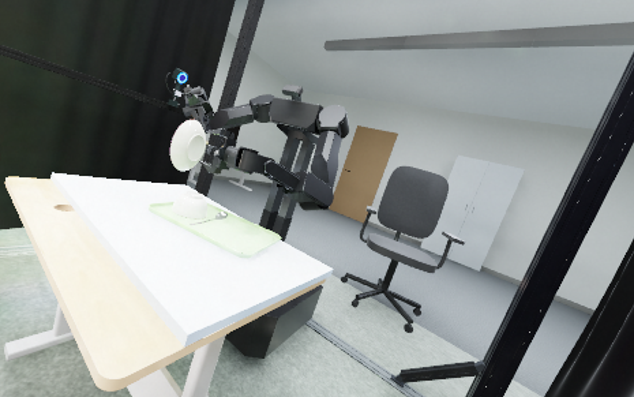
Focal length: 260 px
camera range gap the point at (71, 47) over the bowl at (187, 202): 487 millimeters
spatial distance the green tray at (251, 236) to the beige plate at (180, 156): 350 millimeters
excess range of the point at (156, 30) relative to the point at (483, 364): 374 millimeters
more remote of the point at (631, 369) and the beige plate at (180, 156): the point at (631, 369)
